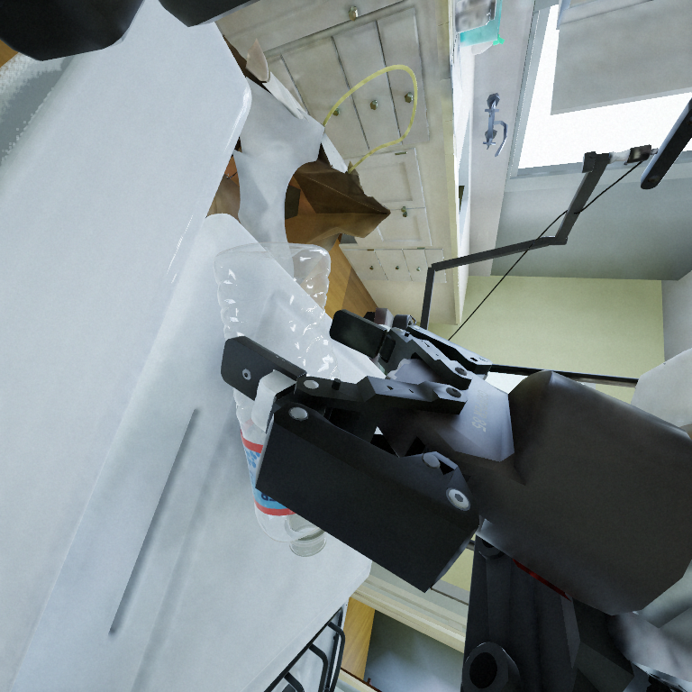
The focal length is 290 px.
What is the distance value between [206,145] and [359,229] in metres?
0.438

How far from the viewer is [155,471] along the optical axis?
0.413ft

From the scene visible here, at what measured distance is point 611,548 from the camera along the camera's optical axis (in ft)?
0.269

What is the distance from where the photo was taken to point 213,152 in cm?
6.9

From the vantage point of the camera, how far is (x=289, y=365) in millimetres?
111

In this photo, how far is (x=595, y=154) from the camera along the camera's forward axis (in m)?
0.614

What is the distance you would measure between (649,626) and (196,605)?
192 mm

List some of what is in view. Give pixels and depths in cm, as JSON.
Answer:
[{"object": "brown paper bag", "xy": [310, 219], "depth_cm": 60.3}]

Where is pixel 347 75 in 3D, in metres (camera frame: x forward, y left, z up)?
(1.102, -0.005, 1.035)

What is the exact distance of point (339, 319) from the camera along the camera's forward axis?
0.644 ft

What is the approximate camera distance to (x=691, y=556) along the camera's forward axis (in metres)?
0.076

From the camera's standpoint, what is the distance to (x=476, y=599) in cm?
15.1

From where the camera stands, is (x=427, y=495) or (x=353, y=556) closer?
(x=427, y=495)

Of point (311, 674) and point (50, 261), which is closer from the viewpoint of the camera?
point (50, 261)

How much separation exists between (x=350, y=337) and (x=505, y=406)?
0.101 meters

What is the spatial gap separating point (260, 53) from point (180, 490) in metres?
0.351

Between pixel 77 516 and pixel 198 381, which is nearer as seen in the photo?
pixel 77 516

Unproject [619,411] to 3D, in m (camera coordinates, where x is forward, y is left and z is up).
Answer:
(0.097, -0.092, -0.022)
